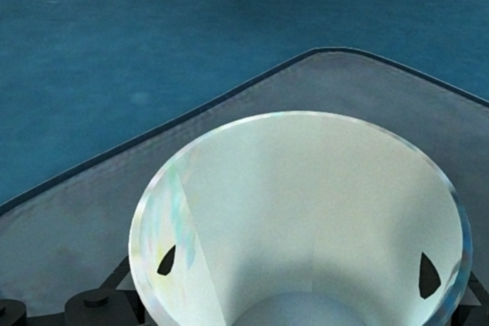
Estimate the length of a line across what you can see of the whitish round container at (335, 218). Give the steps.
Real size ≈ 8.0 cm
Opposite edges: (133, 218), (467, 218)
Size in pixels = 467 - 133 = 334 px
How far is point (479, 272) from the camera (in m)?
0.238
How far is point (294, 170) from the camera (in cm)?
16.0
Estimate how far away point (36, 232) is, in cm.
24.6
